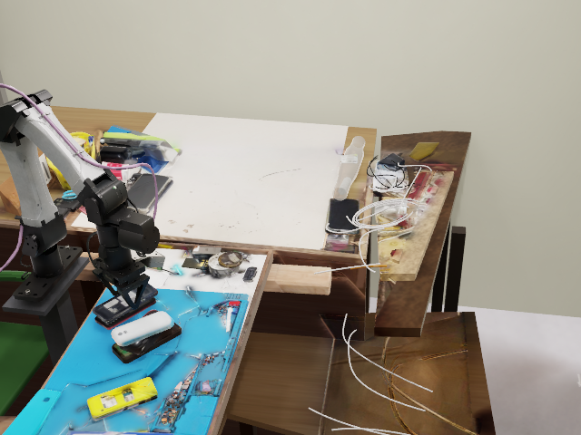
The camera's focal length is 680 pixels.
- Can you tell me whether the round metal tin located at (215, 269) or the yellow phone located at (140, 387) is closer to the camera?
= yellow phone
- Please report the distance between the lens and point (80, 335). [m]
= 1.4
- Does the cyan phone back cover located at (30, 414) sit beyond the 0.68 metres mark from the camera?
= yes
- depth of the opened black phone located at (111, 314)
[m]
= 1.4
